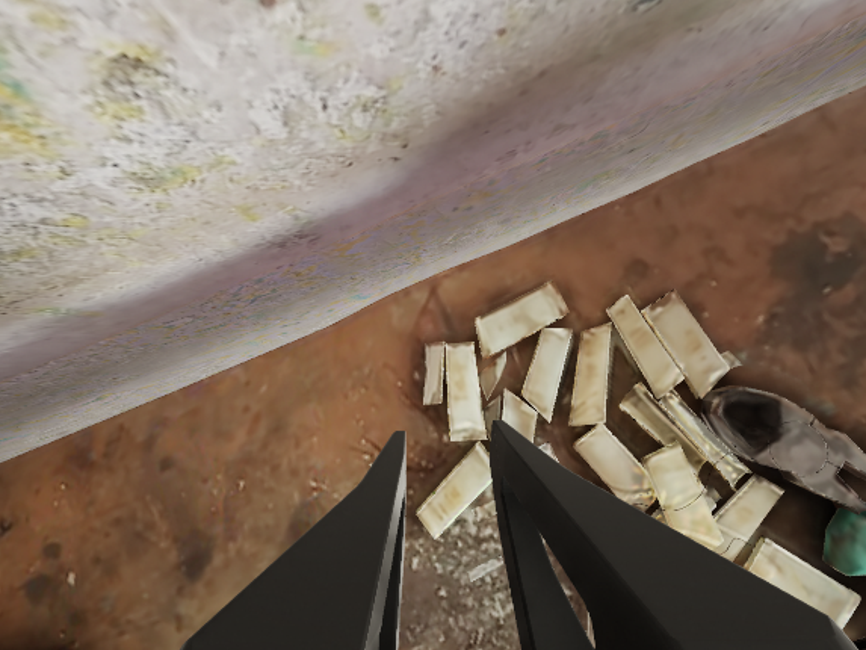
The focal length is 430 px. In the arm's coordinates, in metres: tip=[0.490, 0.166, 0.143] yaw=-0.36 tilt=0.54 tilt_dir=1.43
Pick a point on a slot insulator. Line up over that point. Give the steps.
Slot insulator: pixel (458, 378)
Spot straight below the gripper: (455, 414)
Gap right in the picture ≈ 0.002 m
Gap up in the picture ≈ 0.015 m
Picture right, in the arm's axes = (cos(yaw), sin(yaw)) = (cos(-0.36), sin(-0.36)) = (0.936, -0.352)
Picture up, in the arm's axes = (-sin(yaw), cos(yaw)) = (0.352, 0.936)
Move = gap right * picture right + gap up * picture up = 0.002 * (0.936, -0.352) + 0.015 * (0.352, 0.936) = (0.007, 0.013) m
Target = tip + move = (0.490, 0.166) + (0.007, 0.013) = (0.497, 0.179) m
Length of the move = sqrt(0.007^2 + 0.013^2) = 0.015 m
Lined up to begin with (within 0.02 m)? 0.015 < 0.02, so yes
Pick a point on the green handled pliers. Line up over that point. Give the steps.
Green handled pliers: pixel (856, 535)
Spot straight below the gripper: (455, 414)
Gap right in the picture ≈ 0.140 m
Gap up in the picture ≈ -0.038 m
Picture right, in the arm's axes = (cos(yaw), sin(yaw)) = (cos(-0.36), sin(-0.36)) = (0.936, -0.352)
Picture up, in the arm's axes = (-sin(yaw), cos(yaw)) = (0.352, 0.936)
Move = gap right * picture right + gap up * picture up = 0.140 * (0.936, -0.352) + (-0.038) * (0.352, 0.936) = (0.118, -0.085) m
Target = tip + move = (0.490, 0.166) + (0.118, -0.085) = (0.608, 0.081) m
Length of the move = sqrt(0.118^2 + (-0.085)^2) = 0.145 m
Lined up to begin with (within 0.02 m)? 0.145 >= 0.02, so no
